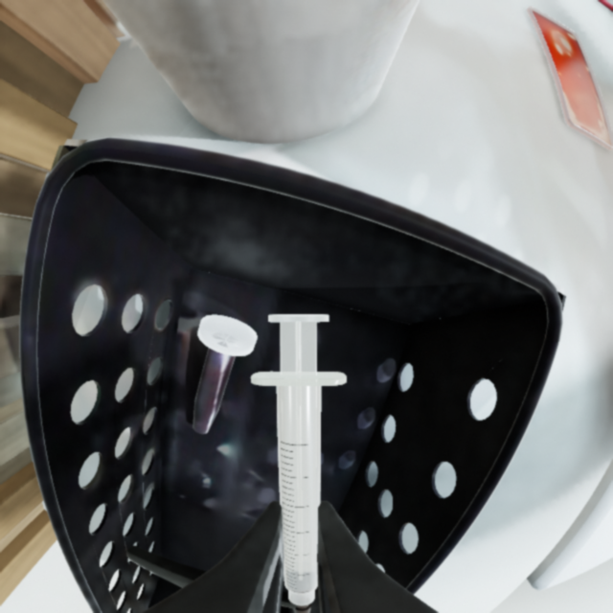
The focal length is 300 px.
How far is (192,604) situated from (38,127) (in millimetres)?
201

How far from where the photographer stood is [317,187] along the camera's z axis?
1.73 inches

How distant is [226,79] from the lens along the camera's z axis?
2.92 inches

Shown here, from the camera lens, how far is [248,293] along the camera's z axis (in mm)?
129

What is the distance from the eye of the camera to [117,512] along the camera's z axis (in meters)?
0.09

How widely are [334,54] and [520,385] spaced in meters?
0.11

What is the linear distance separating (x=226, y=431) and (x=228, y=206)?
4.57 inches

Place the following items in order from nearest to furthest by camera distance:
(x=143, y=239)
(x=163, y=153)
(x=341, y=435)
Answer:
(x=163, y=153) < (x=143, y=239) < (x=341, y=435)

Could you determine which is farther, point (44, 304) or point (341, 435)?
point (341, 435)

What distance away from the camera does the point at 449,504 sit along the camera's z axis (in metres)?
0.07

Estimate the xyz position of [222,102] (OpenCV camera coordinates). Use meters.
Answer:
(-0.031, -0.075, 0.089)

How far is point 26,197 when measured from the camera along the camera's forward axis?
115mm

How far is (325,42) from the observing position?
2.43 inches

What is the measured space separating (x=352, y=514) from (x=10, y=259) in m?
0.23

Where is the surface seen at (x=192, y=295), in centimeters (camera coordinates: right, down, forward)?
(-5.2, -0.5, 12.9)

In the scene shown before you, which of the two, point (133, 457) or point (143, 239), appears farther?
point (133, 457)

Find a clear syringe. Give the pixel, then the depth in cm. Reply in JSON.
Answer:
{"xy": [305, 397], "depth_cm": 6.3}

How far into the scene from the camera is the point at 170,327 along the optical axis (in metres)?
0.12
